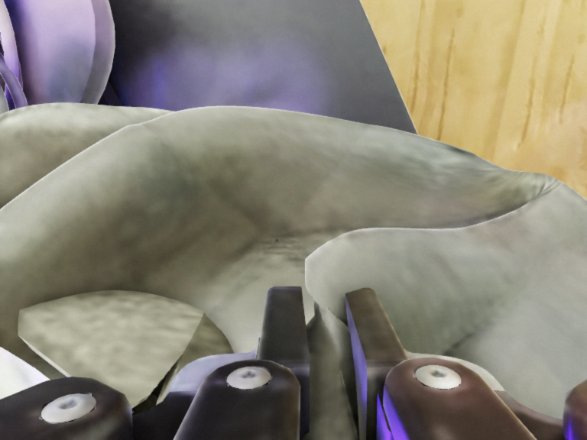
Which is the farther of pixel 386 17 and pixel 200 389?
pixel 386 17

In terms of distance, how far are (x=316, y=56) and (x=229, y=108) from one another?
0.133 metres

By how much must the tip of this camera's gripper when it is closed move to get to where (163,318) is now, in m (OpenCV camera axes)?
(-0.042, 0.004, 0.037)

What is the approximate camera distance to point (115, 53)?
0.969ft

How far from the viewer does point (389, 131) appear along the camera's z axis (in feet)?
0.520

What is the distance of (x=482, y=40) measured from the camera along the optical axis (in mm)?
913

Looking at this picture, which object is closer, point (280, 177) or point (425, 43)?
point (280, 177)

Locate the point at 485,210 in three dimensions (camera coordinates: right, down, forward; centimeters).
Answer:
(6.1, -0.3, 15.8)

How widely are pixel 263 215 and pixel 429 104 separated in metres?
0.885

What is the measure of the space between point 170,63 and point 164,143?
173mm

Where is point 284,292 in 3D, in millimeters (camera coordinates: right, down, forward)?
(-2, 14, 95)

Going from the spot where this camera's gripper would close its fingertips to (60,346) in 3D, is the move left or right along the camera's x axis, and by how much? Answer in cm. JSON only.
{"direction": "left", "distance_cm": 6.6}

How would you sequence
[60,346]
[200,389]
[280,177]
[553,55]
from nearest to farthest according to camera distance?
[200,389] < [60,346] < [280,177] < [553,55]

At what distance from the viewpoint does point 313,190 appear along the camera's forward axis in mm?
157

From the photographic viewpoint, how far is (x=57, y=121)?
6.07 inches

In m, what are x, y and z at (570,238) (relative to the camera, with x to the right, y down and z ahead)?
(0.083, 0.006, 0.147)

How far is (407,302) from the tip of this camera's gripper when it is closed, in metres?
0.020

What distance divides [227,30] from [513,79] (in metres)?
0.797

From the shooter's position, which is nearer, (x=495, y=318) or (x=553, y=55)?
(x=495, y=318)

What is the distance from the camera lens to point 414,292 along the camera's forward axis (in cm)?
10.7

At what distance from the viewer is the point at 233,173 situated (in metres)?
0.148

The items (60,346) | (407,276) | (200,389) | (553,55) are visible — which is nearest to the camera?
(200,389)

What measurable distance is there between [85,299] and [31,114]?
0.060 meters

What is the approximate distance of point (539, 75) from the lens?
907mm

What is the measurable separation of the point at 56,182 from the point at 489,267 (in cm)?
11.3

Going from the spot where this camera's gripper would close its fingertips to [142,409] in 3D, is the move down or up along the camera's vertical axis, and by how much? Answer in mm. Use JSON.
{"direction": "down", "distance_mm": 29}

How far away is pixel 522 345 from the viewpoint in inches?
4.68
